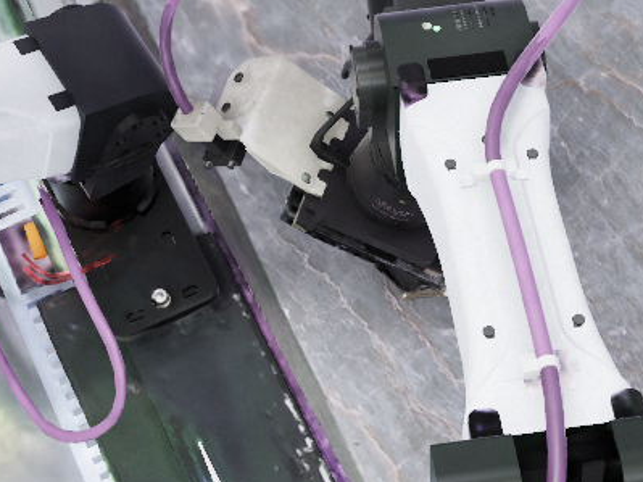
What's the camera's distance to the spot at (x=221, y=237) (cm)? No need to be exact. Number only. Answer: 95
How far into the scene is the spot at (x=408, y=155), counting from the camera (cm)? No need to be exact. Number only. Answer: 64
Now find how far the spot at (x=179, y=115) is from the spot at (x=116, y=249). Use cm. No need to be exact. Number only. Answer: 14
What distance separates the spot at (x=319, y=137) from the camera (cm)? No need to be exact. Number only. Answer: 80
Could you work out the distance between the spot at (x=216, y=421) and the spot at (x=319, y=137) (cm)? No need to be exact. Number only. Answer: 19
Figure out the depth difference between the spot at (x=315, y=23) and the closer spot at (x=179, y=115)
Use cm. No need to be exact. Number only. Answer: 20
For this image, is the spot at (x=116, y=249) less than 200 cm away from the camera? Write 1 for yes and 0 for no. Answer: 1
What's the range from the camera to the spot at (x=216, y=421) (cm)? No need to be exact. Number only. Answer: 88
